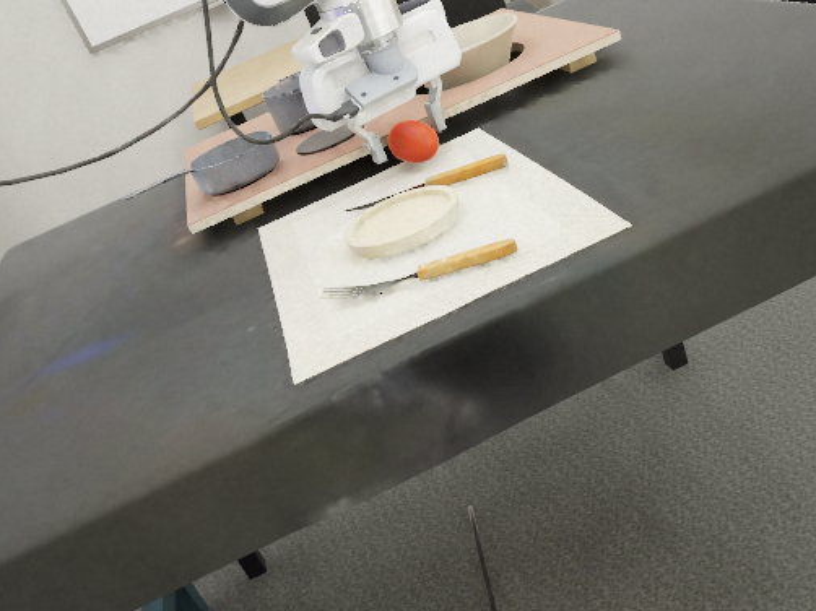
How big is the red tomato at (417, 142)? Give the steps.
Real span ≈ 6.3 cm
Opposite edges: (388, 142), (438, 142)
Apparent span = 438 − 388 = 50 px
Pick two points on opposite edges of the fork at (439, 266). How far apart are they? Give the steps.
Real span ≈ 18.3 cm
Opposite edges: (325, 298), (516, 246)
Apparent span = √((516 − 325)² + (298 − 246)²) = 198 px
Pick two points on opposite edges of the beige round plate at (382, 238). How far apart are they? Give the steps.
Real span ≈ 12.5 cm
Opposite edges: (350, 248), (458, 194)
Apparent span = √((458 − 350)² + (248 − 194)²) = 121 px
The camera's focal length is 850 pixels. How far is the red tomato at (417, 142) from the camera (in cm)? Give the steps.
Depth = focal length × real span ÷ apparent span = 850 × 6.3 ÷ 50 = 107.1 cm
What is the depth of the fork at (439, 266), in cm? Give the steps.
Depth = focal length × real span ÷ apparent span = 850 × 18.3 ÷ 198 = 78.6 cm
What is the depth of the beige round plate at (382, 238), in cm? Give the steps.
Depth = focal length × real span ÷ apparent span = 850 × 12.5 ÷ 121 = 87.8 cm
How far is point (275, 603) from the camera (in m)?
1.724
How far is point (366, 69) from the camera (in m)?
0.991
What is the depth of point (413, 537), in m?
1.744
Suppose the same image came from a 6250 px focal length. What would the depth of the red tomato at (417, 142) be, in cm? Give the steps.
Depth = focal length × real span ÷ apparent span = 6250 × 6.3 ÷ 50 = 787.5 cm
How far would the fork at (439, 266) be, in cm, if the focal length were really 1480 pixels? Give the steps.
Depth = focal length × real span ÷ apparent span = 1480 × 18.3 ÷ 198 = 136.8 cm
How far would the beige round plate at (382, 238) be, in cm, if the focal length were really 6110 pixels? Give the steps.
Depth = focal length × real span ÷ apparent span = 6110 × 12.5 ÷ 121 = 631.2 cm
